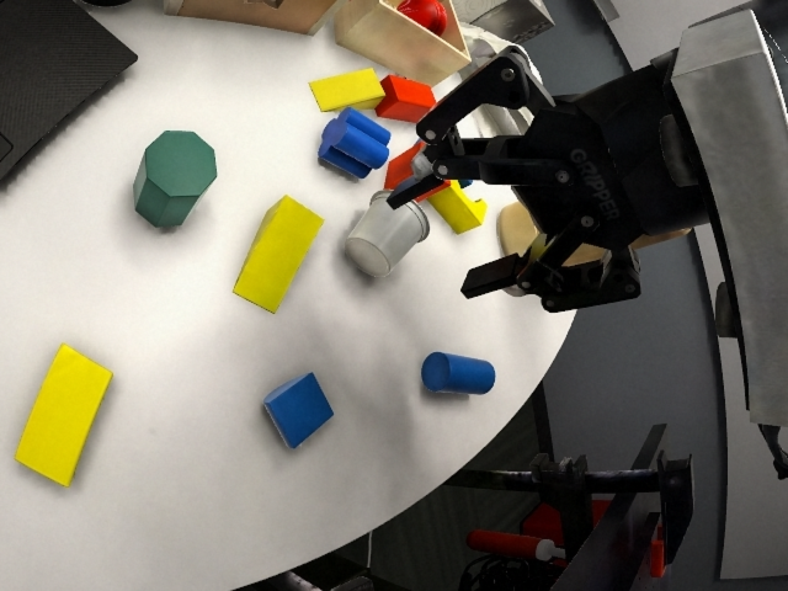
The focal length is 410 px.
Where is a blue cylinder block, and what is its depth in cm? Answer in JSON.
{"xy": [463, 376], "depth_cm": 29.9}
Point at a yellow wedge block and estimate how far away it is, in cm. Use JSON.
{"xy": [266, 259], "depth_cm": 22.8}
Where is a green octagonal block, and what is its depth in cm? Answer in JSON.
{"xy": [181, 186], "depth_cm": 17.1}
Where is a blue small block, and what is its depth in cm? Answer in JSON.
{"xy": [298, 418], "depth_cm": 21.1}
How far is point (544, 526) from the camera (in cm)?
143.7
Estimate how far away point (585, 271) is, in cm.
21.4
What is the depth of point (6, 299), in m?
0.13
